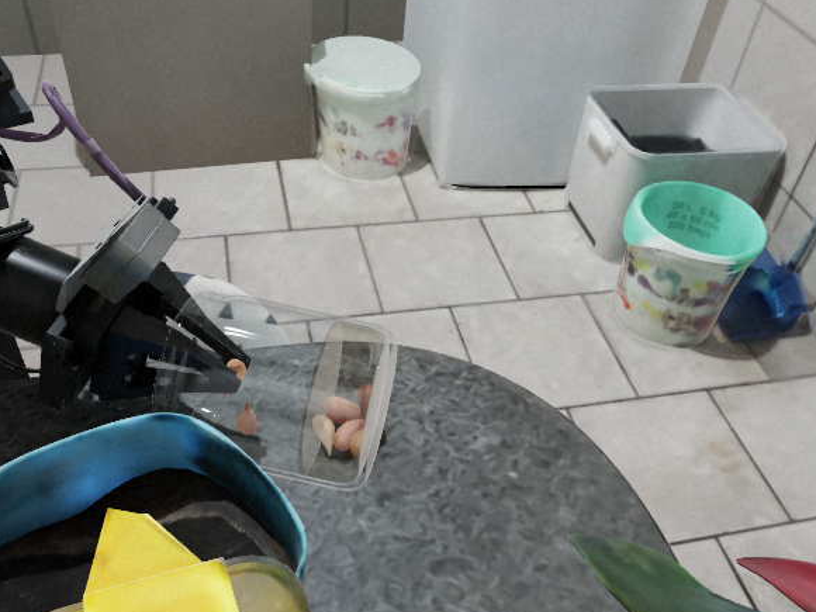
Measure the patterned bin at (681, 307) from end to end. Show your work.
Actual size ≈ 36.6 cm
Endpoints: (628, 332), (720, 190)
Apparent size = sqrt((720 - 628)^2 + (332 - 190)^2) = 169 px
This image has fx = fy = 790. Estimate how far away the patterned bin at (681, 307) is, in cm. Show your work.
Distance from the camera = focal length * actual size / apparent size = 790 * 36.6 / 169 = 171.1 cm
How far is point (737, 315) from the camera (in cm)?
176.5
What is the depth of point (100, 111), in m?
1.875
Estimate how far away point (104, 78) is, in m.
1.821
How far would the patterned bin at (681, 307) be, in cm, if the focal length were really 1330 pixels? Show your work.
Distance from the camera = focal length * actual size / apparent size = 1330 * 36.6 / 169 = 288.0 cm
